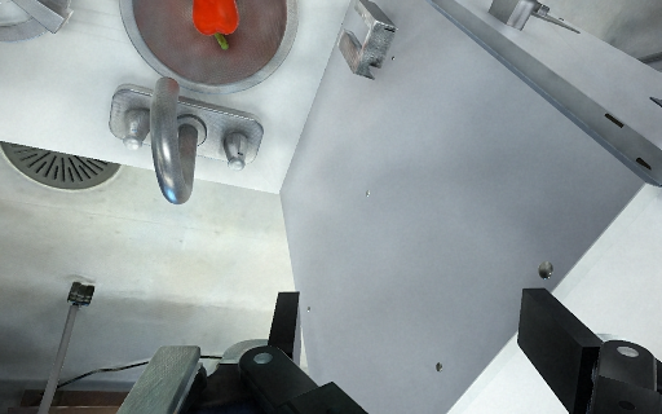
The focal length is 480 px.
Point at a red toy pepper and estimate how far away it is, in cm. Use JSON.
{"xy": [206, 18], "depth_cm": 47.3}
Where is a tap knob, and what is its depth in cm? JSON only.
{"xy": [140, 118], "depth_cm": 46.5}
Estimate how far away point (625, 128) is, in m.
0.169
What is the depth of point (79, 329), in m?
1.304
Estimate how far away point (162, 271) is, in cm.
123.1
